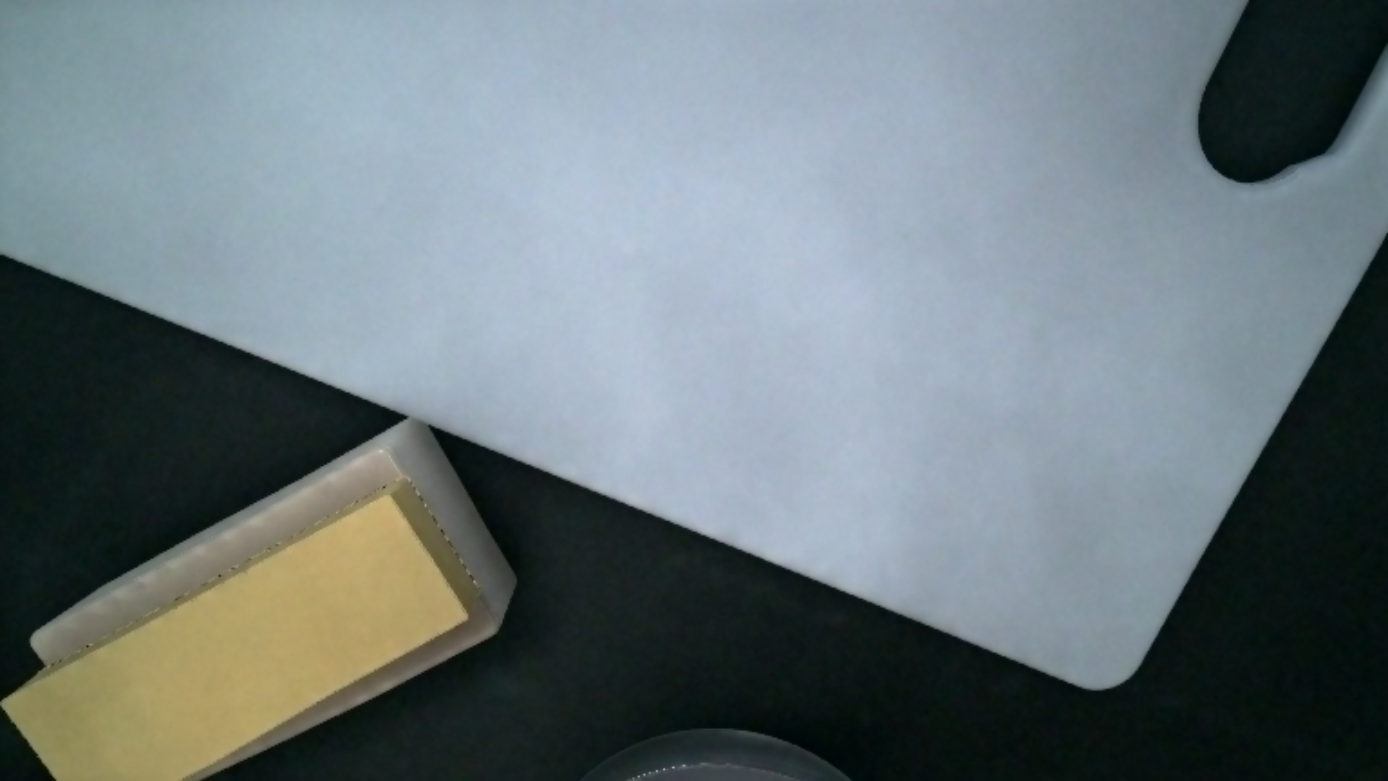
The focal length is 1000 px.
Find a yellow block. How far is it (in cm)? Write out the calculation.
Pixel: (129, 720)
Edges: (41, 762), (449, 543)
Size in the image = √((449 - 41)² + (762 - 543)²) = 463 px
Actual size ≈ 8.0 cm
Distance from the camera = focal length · actual size / size in the image = 1000 · 8.0 / 463 = 17.3 cm
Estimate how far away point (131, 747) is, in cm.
16.9
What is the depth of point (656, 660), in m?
0.202
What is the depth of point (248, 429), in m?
0.192
